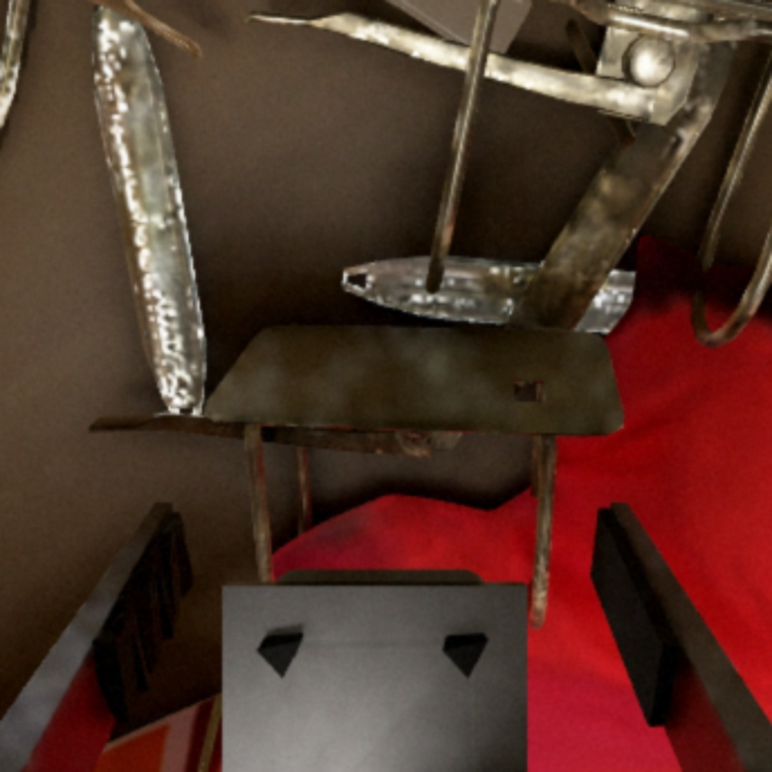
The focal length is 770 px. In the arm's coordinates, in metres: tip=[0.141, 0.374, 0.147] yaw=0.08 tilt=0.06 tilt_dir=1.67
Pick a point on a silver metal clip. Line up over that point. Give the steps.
Silver metal clip: at (658, 84)
Where the gripper would land: (394, 441)
Gap right in the picture ≈ 0.060 m
Gap up in the picture ≈ 0.099 m
Picture right, in the arm's axes = (cos(yaw), sin(yaw)) = (cos(0.08), sin(0.08)) = (0.997, 0.080)
Picture up, in the arm's axes = (-sin(yaw), cos(yaw)) = (-0.080, 0.997)
Move = gap right · picture right + gap up · picture up = 0.060 · (0.997, 0.080) + 0.099 · (-0.080, 0.997) = (0.052, 0.104) m
Target = tip + move = (0.141, 0.374) + (0.052, 0.104) = (0.193, 0.478) m
Length of the move = √(0.052² + 0.104²) = 0.116 m
Lined up before the move (within 0.02 m)? 0.116 ≥ 0.02, so no
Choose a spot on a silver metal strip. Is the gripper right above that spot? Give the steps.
Silver metal strip: at (129, 117)
Where the gripper would land: (394, 441)
Gap right in the picture ≈ -0.068 m
Gap up in the picture ≈ 0.093 m
Picture right, in the arm's axes = (cos(yaw), sin(yaw)) = (cos(0.08), sin(0.08)) = (0.997, 0.080)
Picture up, in the arm's axes = (-sin(yaw), cos(yaw)) = (-0.080, 0.997)
Move = gap right · picture right + gap up · picture up = -0.068 · (0.997, 0.080) + 0.093 · (-0.080, 0.997) = (-0.075, 0.087) m
Target = tip + move = (0.141, 0.374) + (-0.075, 0.087) = (0.066, 0.461) m
Length of the move = √((-0.075)² + 0.087²) = 0.115 m
Lined up (within 0.02 m)? 0.115 ≥ 0.02, so no
